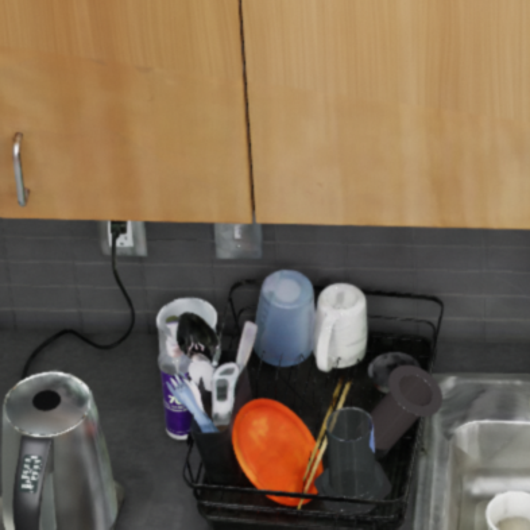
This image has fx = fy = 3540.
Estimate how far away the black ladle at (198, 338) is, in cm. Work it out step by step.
Physical size ≈ 6.3 cm
Edge pixels: (176, 332), (220, 345)
Size in pixels = √((220 - 176)² + (345 - 332)²) = 46 px
Depth = focal length · physical size / size in pixels = 3540 · 6.3 / 46 = 484.8 cm
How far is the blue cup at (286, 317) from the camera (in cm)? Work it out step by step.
Physical size ≈ 8.2 cm
Edge pixels: (256, 315), (314, 320)
Size in pixels = √((314 - 256)² + (320 - 315)²) = 58 px
Depth = focal length · physical size / size in pixels = 3540 · 8.2 / 58 = 500.5 cm
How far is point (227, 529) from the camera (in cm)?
481.7
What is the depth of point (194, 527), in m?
4.847
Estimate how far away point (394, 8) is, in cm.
433.7
